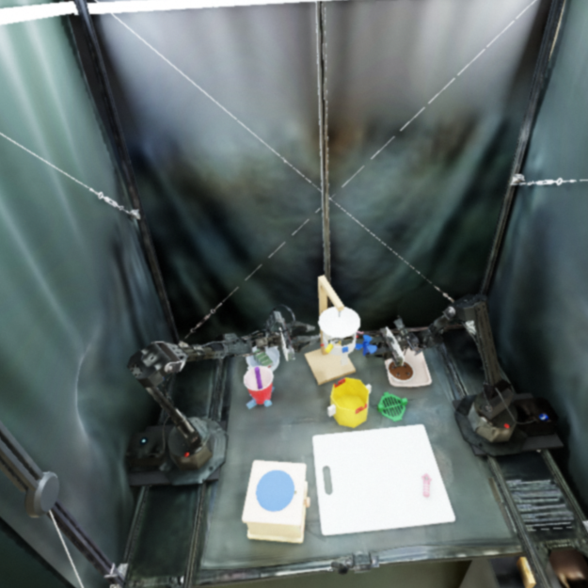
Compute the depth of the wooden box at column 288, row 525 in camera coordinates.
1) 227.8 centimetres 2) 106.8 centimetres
2)
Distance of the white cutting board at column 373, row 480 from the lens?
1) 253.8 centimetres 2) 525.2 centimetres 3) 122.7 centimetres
3)
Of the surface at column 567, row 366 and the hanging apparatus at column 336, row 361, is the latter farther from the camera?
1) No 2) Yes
2)
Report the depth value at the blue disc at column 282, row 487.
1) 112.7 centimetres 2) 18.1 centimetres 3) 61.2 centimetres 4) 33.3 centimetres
1)
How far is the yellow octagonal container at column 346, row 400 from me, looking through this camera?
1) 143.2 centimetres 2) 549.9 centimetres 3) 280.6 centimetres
1)
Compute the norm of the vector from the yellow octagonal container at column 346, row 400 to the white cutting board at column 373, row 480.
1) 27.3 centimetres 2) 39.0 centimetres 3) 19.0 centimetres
1)
